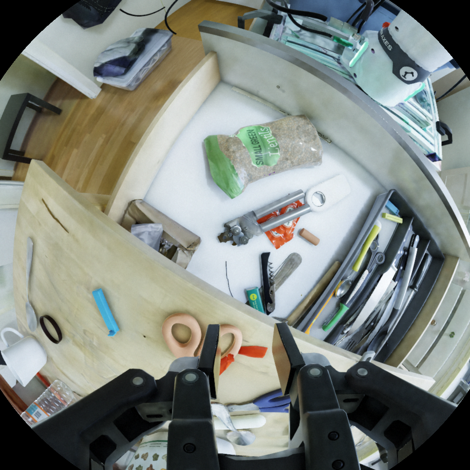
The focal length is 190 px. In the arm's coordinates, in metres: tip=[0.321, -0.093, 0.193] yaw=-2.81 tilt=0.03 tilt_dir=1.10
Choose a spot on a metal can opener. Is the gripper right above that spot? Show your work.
Metal can opener: pixel (243, 231)
Spot straight below the gripper: (241, 248)
Offset right in the image ≈ 0.003 m
Offset up in the image ≈ 0.034 m
Image right, in the arm's axes = (cos(yaw), sin(yaw)) = (cos(-2.81), sin(-2.81)) = (-0.946, -0.326)
Image up, in the arm's axes = (-sin(yaw), cos(yaw)) = (0.326, -0.946)
Move = offset right * image right + offset up * image up = 0.003 * (-0.946, -0.326) + 0.034 * (0.326, -0.946) = (0.008, -0.033) m
Target = tip + move = (0.321, -0.093) + (0.008, -0.033) = (0.329, -0.126) m
Distance to move = sqrt(0.008^2 + (-0.033)^2) = 0.034 m
Lined up (within 0.02 m)? 0.034 >= 0.02, so no
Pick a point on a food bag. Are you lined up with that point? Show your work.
Food bag: pixel (276, 148)
Spot straight below the gripper: (241, 248)
Offset right in the image ≈ 0.059 m
Offset up in the image ≈ 0.177 m
Image right, in the arm's axes = (cos(yaw), sin(yaw)) = (cos(-2.81), sin(-2.81)) = (-0.946, -0.326)
Image up, in the arm's axes = (-sin(yaw), cos(yaw)) = (0.326, -0.946)
Move = offset right * image right + offset up * image up = 0.059 * (-0.946, -0.326) + 0.177 * (0.326, -0.946) = (0.002, -0.187) m
Target = tip + move = (0.321, -0.093) + (0.002, -0.187) = (0.323, -0.280) m
Distance to move = sqrt(0.002^2 + (-0.187)^2) = 0.187 m
Lined up (within 0.02 m)? 0.187 >= 0.02, so no
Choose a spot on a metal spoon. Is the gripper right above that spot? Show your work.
Metal spoon: pixel (246, 437)
Spot straight below the gripper: (241, 248)
Offset right in the image ≈ 0.011 m
Offset up in the image ≈ -0.323 m
Image right, in the arm's axes = (cos(yaw), sin(yaw)) = (cos(-2.81), sin(-2.81)) = (-0.946, -0.326)
Image up, in the arm's axes = (-sin(yaw), cos(yaw)) = (0.326, -0.946)
Move = offset right * image right + offset up * image up = 0.011 * (-0.946, -0.326) + (-0.323) * (0.326, -0.946) = (-0.116, 0.302) m
Target = tip + move = (0.321, -0.093) + (-0.116, 0.302) = (0.205, 0.209) m
Distance to move = sqrt((-0.116)^2 + 0.302^2) = 0.324 m
Lined up (within 0.02 m)? 0.324 >= 0.02, so no
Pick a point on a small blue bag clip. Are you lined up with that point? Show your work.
Small blue bag clip: pixel (104, 306)
Spot straight below the gripper: (241, 248)
Offset right in the image ≈ -0.160 m
Offset up in the image ≈ -0.034 m
Image right, in the arm's axes = (cos(yaw), sin(yaw)) = (cos(-2.81), sin(-2.81)) = (-0.946, -0.326)
Image up, in the arm's axes = (-sin(yaw), cos(yaw)) = (0.326, -0.946)
Move = offset right * image right + offset up * image up = -0.160 * (-0.946, -0.326) + (-0.034) * (0.326, -0.946) = (0.140, 0.084) m
Target = tip + move = (0.321, -0.093) + (0.140, 0.084) = (0.461, -0.009) m
Distance to move = sqrt(0.140^2 + 0.084^2) = 0.163 m
Lined up (within 0.02 m)? 0.163 >= 0.02, so no
